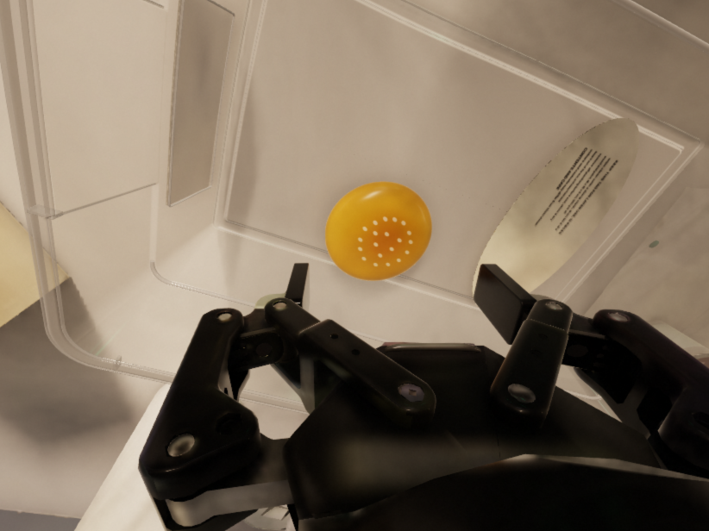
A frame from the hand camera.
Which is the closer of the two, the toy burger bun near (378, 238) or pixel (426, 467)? Pixel (426, 467)
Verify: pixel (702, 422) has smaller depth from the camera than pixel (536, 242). Yes
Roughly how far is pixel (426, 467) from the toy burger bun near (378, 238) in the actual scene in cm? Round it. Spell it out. Fifteen centimetres
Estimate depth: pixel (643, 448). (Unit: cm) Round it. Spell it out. Seven centimetres
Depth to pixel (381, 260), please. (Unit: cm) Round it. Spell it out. Twenty-one centimetres
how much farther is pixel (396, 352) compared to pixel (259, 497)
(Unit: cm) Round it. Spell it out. Three centimetres
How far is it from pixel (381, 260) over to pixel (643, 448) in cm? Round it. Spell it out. Fifteen centimetres
